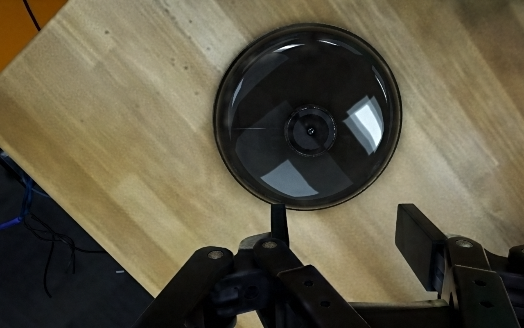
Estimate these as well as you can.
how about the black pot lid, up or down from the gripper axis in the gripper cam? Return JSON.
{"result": "up"}
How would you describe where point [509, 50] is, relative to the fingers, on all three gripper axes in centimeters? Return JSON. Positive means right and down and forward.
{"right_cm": 11.4, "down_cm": -8.2, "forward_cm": 7.5}
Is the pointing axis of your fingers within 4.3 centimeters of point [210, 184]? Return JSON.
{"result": false}
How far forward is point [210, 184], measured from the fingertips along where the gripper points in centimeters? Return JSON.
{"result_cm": 7.7}
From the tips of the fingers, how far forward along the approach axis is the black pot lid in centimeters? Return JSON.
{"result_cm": 4.4}
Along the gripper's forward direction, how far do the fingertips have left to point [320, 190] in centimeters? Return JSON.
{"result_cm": 6.0}
